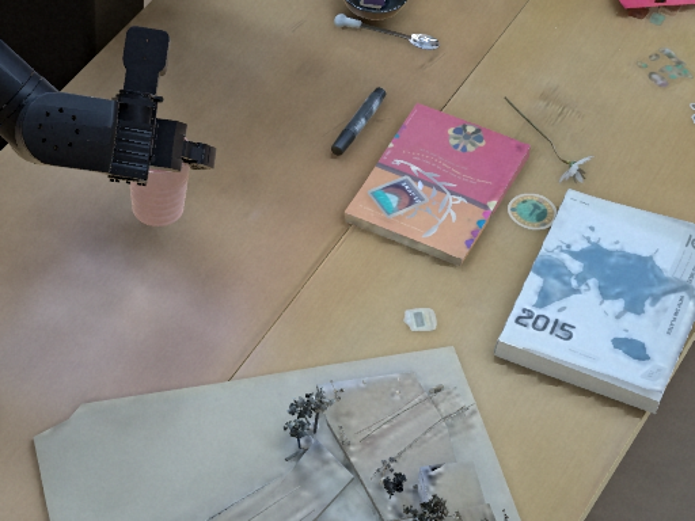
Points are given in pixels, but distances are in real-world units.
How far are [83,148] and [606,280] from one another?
72.3 centimetres

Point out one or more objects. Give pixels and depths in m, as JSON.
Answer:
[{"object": "green round sticker", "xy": [534, 206], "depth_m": 2.578}, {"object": "black marker", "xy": [363, 120], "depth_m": 2.637}, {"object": "silver long spoon", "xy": [341, 19], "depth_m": 2.778}]

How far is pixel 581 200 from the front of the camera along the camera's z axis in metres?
2.55

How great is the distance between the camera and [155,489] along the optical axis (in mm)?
2239

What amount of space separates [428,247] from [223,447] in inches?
15.69

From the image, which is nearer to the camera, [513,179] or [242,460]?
[242,460]

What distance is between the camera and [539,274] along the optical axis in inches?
96.79

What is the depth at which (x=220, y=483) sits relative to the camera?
225.0cm

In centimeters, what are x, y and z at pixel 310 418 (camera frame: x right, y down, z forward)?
(-4.3, 18.3, 232.0)

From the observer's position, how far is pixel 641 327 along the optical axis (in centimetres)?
241.5

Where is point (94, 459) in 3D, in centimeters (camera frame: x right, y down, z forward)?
(-28.6, 22.4, 225.9)

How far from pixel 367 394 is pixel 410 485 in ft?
0.45

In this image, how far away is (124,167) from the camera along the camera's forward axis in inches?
84.17

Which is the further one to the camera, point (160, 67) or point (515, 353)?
point (515, 353)

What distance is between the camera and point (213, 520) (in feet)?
7.25

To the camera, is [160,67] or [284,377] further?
[284,377]

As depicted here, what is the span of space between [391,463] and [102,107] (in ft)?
1.69

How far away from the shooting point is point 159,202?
240.9cm
